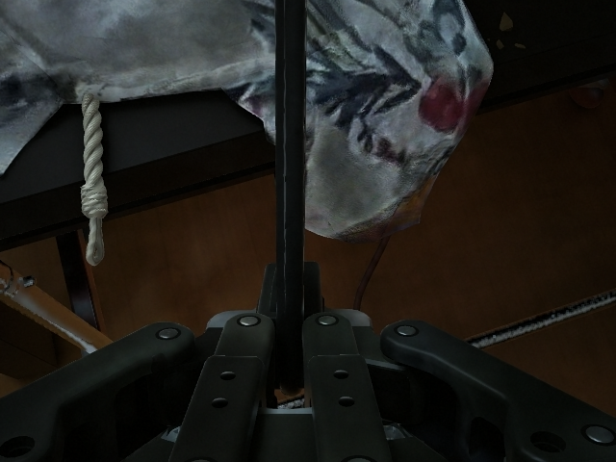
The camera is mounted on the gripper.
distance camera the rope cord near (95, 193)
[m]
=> 0.416 m
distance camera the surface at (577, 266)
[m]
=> 0.893 m
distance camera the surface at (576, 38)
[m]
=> 0.470 m
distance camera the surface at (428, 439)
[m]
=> 0.155 m
